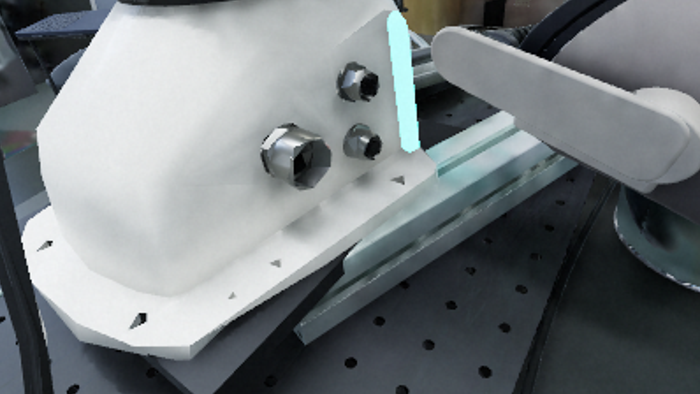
> Would you say the spot at (576, 106) sits under 78 mm away from the camera?
No.
> Of the spot at (405, 81) and the spot at (57, 25), which is a longer way from the camera? Reply in plain English.
Of the spot at (405, 81) and the spot at (57, 25), the one sitting further away is the spot at (57, 25).
> whether the spot at (104, 175) is farther from the viewer than the spot at (352, 275)
No.
> I need to know: is the spot at (201, 74) over 300 mm from the camera?
No.
> For this image, determine the depth of the spot at (442, 257). Reply in plain English.
The distance between the lens and the spot at (442, 257) is 250 mm.
> Give me the direct distance from the spot at (442, 257) to the spot at (201, 74). Reply in plain English.
From the spot at (442, 257) to the spot at (201, 74) it is 156 mm.
